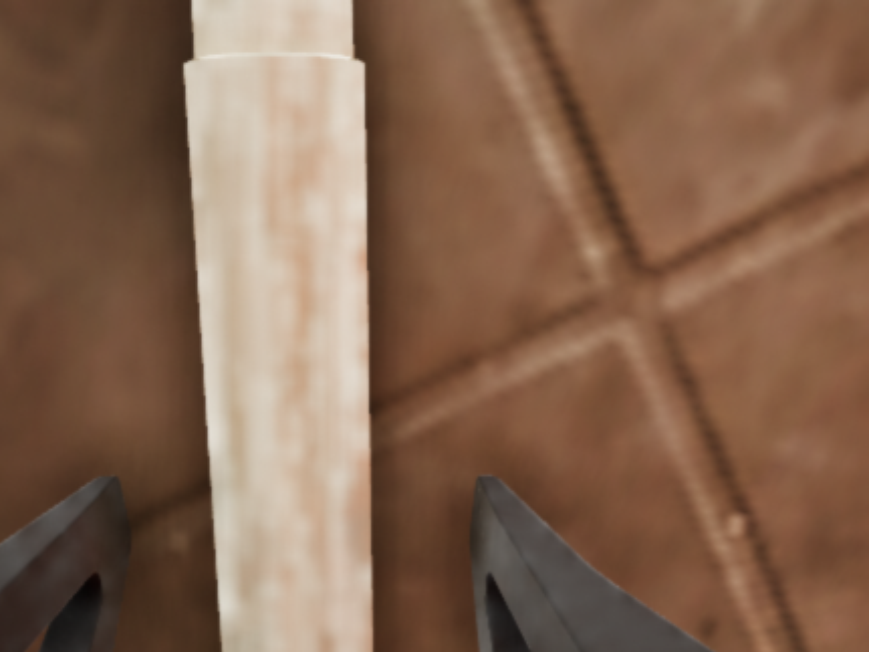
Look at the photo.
**What's the range from the camera to the spot at <361, 75>?**
9.3 cm from the camera.

**Is the gripper pointing at the spot at <361, 75> tightly enough, meaning within 4 cm? Yes or no?**
no

